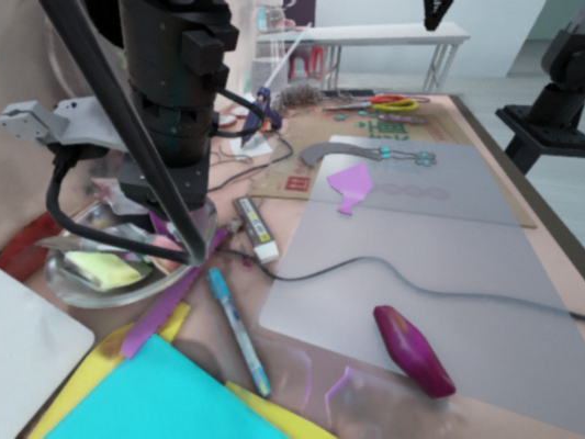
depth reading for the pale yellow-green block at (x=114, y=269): 20.8 centimetres
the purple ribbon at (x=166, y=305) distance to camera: 21.8 centimetres
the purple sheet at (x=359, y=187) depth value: 36.6 centimetres
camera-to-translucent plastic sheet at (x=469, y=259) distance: 27.3 centimetres
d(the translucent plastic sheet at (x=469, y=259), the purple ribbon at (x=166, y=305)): 31.8 centimetres
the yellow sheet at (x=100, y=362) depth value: 18.4 centimetres
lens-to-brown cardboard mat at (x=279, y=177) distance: 39.3 centimetres
